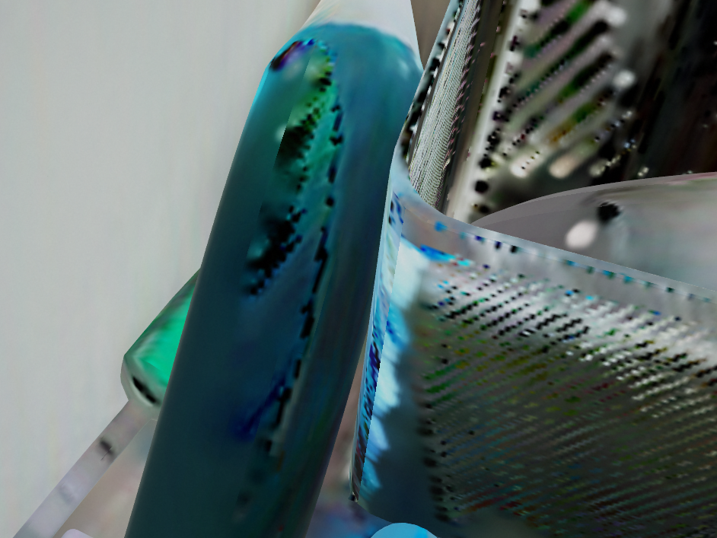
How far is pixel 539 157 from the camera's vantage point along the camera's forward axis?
23.9 cm

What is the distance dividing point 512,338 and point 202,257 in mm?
104

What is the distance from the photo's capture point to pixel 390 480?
215mm

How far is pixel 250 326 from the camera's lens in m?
0.190

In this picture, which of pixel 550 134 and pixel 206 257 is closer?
pixel 206 257

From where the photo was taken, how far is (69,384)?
0.206 meters

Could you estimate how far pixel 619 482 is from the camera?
0.615 ft

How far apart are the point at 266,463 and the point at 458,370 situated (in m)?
0.042

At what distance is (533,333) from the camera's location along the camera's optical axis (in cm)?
15.8

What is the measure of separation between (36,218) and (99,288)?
35 mm

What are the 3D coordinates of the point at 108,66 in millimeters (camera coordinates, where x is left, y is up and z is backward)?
(39, 31, -167)

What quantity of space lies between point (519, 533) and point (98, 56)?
124 millimetres

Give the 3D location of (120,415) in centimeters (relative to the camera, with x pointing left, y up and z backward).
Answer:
(5.0, -3.1, -22.3)

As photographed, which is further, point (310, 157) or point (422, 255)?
point (310, 157)

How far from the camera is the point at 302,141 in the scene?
0.639 feet

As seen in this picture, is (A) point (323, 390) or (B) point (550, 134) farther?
(B) point (550, 134)

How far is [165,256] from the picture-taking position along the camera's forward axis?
0.736 ft
